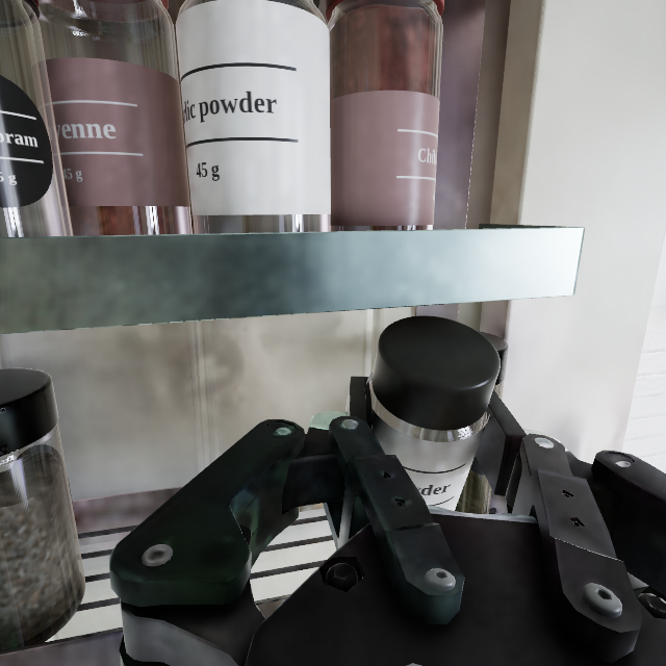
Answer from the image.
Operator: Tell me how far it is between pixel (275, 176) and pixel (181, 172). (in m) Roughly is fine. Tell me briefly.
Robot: Measured in 3D, the distance from pixel (275, 176) to pixel (181, 172) is 0.05 m.
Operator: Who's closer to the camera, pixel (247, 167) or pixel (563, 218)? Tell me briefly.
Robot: Checking pixel (247, 167) against pixel (563, 218), the one with less depth is pixel (247, 167).
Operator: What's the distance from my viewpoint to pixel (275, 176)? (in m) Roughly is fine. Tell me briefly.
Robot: Relative to the camera, pixel (275, 176) sits at a depth of 0.13 m.
